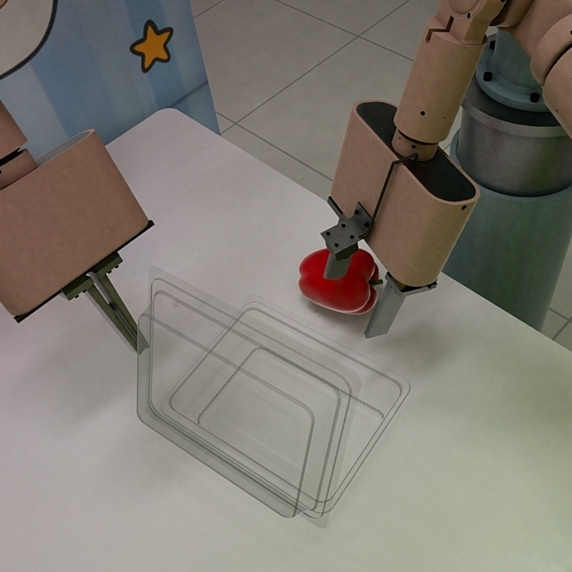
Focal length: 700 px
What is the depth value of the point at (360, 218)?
approx. 631mm
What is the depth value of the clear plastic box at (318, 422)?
approx. 545mm
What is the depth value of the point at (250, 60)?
approx. 2473mm
